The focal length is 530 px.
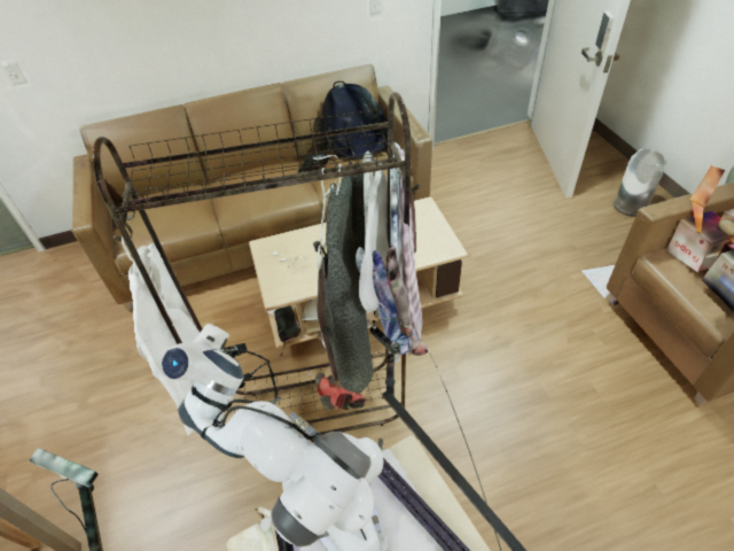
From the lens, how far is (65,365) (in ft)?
9.697

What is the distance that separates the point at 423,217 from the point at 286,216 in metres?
0.782

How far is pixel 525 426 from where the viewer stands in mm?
2582

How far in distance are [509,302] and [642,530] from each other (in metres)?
1.295

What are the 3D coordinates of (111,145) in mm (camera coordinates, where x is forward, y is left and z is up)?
(1528, 729, 372)

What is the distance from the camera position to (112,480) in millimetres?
2503

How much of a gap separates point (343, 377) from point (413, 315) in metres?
0.348

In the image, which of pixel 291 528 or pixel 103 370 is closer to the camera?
pixel 291 528

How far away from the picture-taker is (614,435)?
2.529 m

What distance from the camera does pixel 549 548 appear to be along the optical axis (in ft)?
7.273

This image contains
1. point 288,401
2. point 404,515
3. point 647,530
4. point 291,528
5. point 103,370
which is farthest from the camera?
point 103,370

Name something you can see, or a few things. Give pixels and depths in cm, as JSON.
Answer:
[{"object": "clothes rack", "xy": [390, 161], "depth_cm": 165.5}, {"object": "checked shirt", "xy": [404, 289], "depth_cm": 177.4}]

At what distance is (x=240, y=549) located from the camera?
1581 millimetres

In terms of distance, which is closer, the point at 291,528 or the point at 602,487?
the point at 291,528

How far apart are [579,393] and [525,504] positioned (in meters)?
0.656

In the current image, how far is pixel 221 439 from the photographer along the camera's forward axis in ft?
3.598

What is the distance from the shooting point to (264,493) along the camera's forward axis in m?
2.428

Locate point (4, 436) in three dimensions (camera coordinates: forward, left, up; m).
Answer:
(2.682, 1.820, -0.808)
